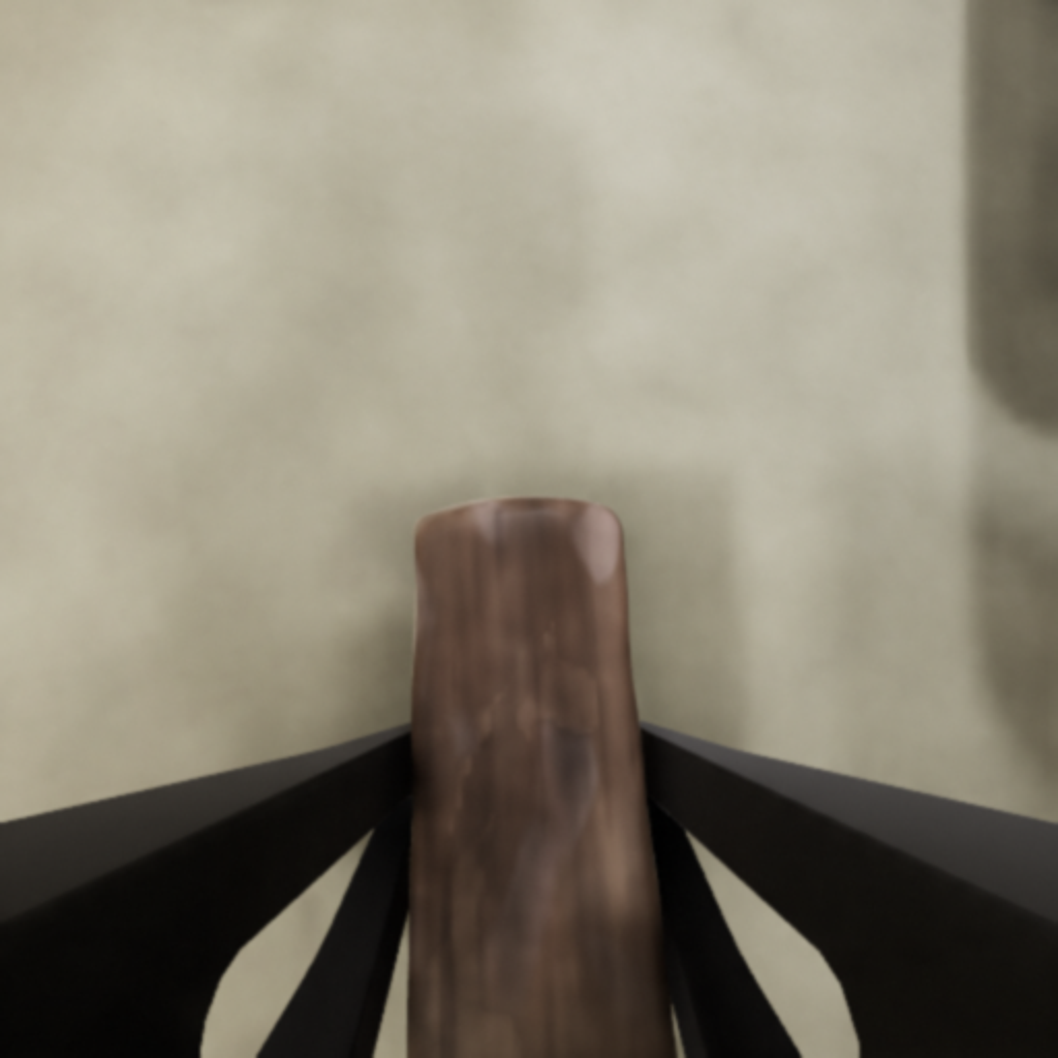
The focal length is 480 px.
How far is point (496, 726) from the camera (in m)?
0.067
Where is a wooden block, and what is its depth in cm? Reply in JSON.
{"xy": [501, 879], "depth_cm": 6.4}
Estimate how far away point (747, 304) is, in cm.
11.6
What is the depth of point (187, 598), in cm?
10.0
